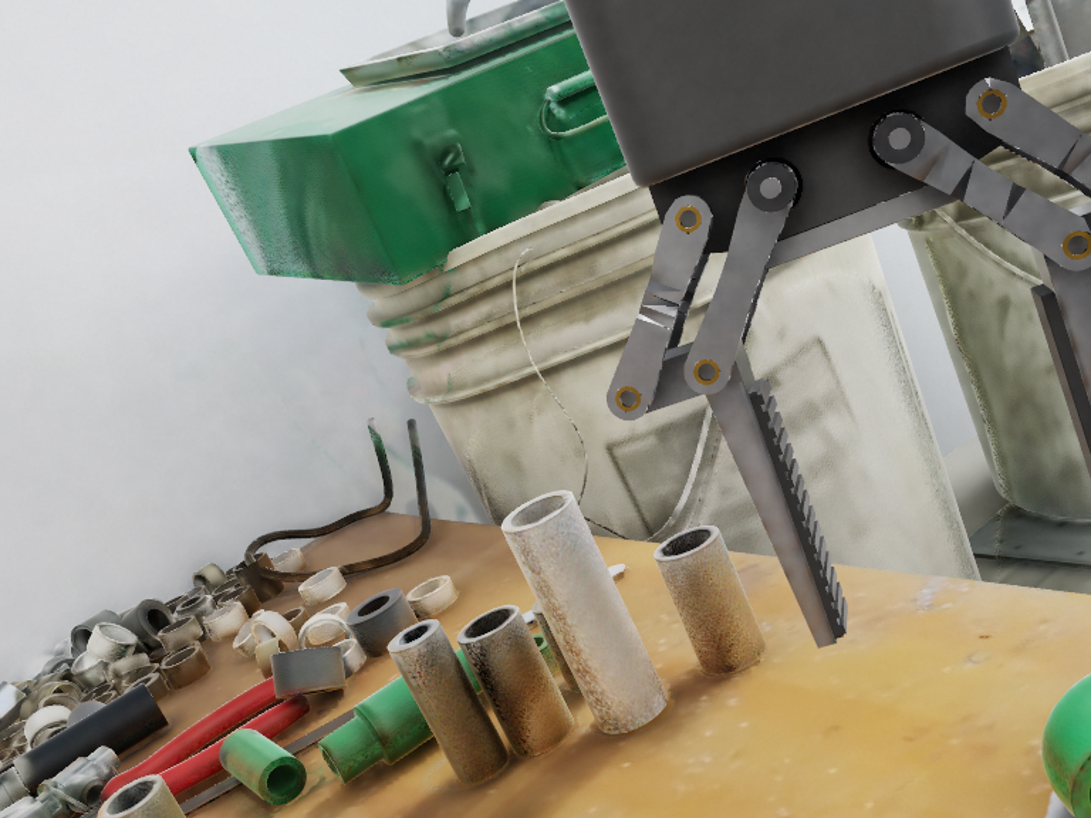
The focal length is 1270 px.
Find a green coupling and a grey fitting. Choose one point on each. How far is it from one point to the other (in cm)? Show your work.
Green coupling: pixel (374, 723), depth ≈ 49.9 cm
Grey fitting: pixel (293, 671), depth ≈ 59.3 cm
Difference in the image plane ≈ 5.1 cm
Depth difference = 59.3 − 49.9 = 9.4 cm
Total distance = √(difference in the image plane² + depth difference²) = √(5.1² + 9.4²) = 10.7 cm
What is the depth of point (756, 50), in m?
0.268
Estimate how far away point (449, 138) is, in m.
0.687
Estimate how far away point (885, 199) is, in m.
0.278
